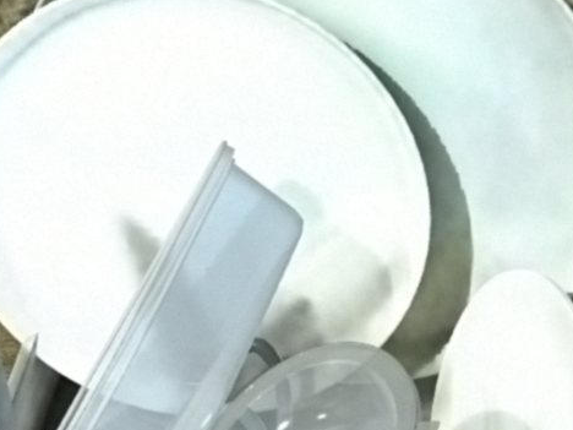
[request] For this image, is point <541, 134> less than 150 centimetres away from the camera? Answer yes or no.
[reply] yes
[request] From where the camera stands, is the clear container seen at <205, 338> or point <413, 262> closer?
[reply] the clear container seen at <205, 338>
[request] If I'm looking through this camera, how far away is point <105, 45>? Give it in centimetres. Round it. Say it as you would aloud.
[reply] ninety-six centimetres
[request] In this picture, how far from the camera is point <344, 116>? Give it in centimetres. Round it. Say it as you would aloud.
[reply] ninety-six centimetres
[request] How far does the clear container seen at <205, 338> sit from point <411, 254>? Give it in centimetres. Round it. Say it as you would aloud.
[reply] eighteen centimetres
